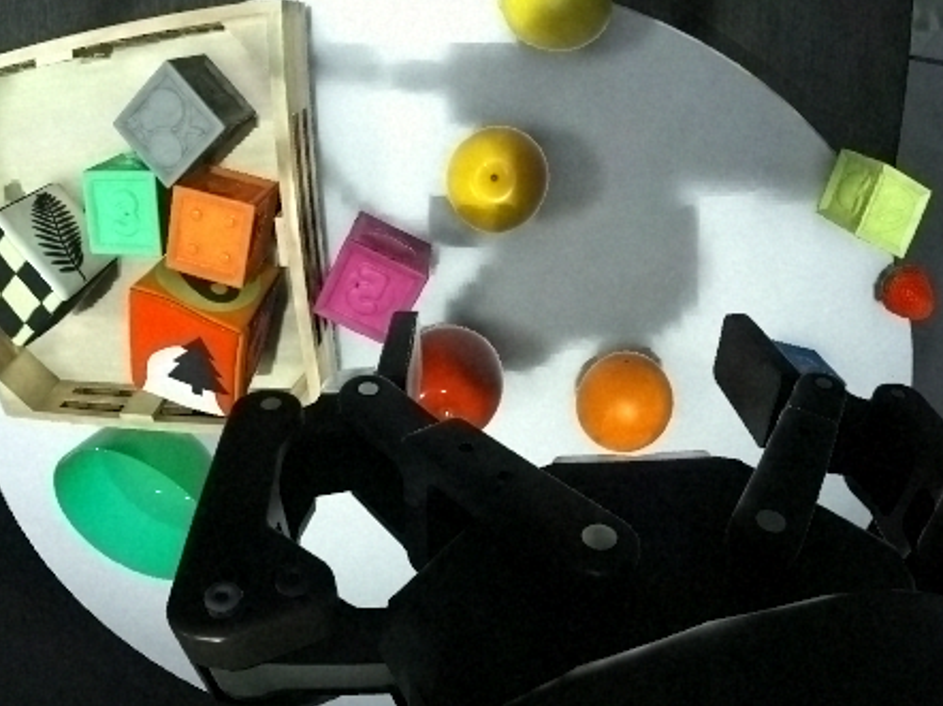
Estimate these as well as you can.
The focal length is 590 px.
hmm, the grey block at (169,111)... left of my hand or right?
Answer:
For the grey block at (169,111), it's left.
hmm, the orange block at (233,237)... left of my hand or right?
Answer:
For the orange block at (233,237), it's left.
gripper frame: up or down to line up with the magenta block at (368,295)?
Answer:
Move down.
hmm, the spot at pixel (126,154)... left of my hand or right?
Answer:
For the spot at pixel (126,154), it's left.
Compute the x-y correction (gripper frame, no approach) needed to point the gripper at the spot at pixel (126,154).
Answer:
To center the spot at pixel (126,154) on the tool axis, the gripper moves 26.1 cm to the left and 2.6 cm up.
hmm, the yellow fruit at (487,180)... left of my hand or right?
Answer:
For the yellow fruit at (487,180), it's left.
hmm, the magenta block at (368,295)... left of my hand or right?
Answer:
For the magenta block at (368,295), it's left.
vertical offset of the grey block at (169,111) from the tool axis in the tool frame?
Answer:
The TCP, moving up or down in the gripper's frame to center on the grey block at (169,111), needs to go 5.5 cm up.
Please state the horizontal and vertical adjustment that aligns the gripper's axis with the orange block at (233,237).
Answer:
Move the gripper 16.8 cm to the left and 2.3 cm down.
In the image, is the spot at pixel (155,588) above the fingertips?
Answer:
No.
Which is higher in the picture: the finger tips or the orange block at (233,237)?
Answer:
In the picture, the orange block at (233,237) appears higher than the finger tips.
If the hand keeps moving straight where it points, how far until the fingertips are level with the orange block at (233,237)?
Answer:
About 16.0 cm, forward only.
